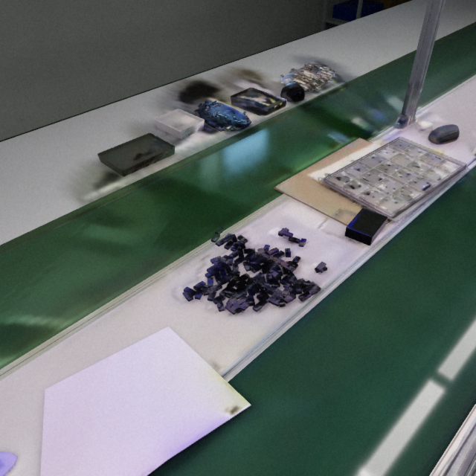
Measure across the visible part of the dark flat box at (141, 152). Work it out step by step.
Physical span: about 25.6 cm
Edges: (107, 166), (167, 142)
Span in pixels = sqrt((167 - 107)^2 + (166 - 142)^2) = 65 px
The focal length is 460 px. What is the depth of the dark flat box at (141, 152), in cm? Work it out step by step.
Depth = focal length * physical span / span in pixels = 460 * 25.6 / 65 = 181.2 cm
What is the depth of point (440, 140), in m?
1.848
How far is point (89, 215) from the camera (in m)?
1.498
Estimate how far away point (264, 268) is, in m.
1.287
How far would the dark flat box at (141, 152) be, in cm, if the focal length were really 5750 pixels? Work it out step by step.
Depth = focal length * physical span / span in pixels = 5750 * 25.6 / 65 = 2264.6 cm
